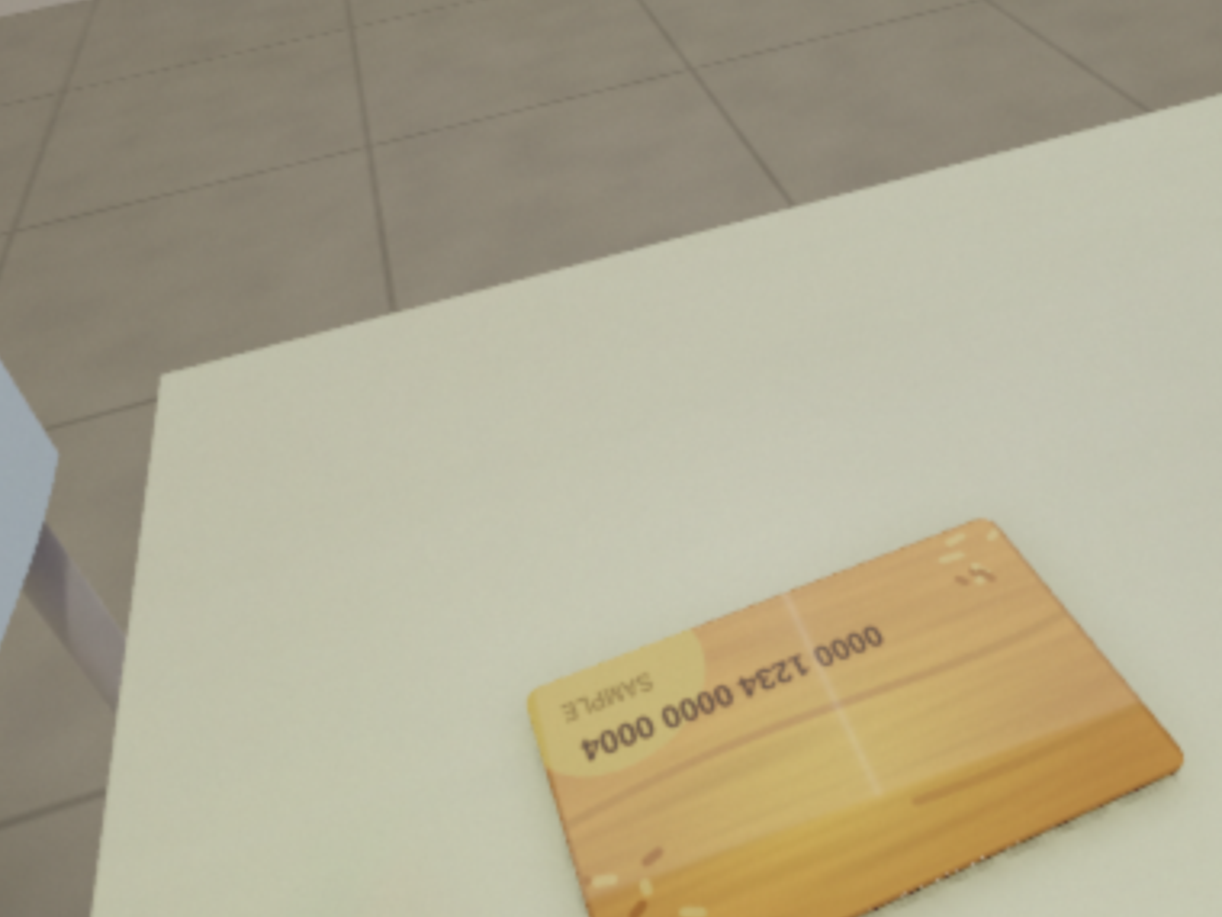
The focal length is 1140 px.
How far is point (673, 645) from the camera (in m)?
0.191
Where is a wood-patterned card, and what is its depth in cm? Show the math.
Position in the image: (943, 683)
Opposite edges: (572, 860), (1081, 627)
Apparent size = sqrt((1081 - 572)**2 + (860 - 627)**2) = 560 px
Actual size ~ 8.7 cm
Depth = focal length * actual size / apparent size = 1140 * 8.7 / 560 = 17.7 cm
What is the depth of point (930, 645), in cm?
18.5
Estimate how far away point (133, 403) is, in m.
1.507
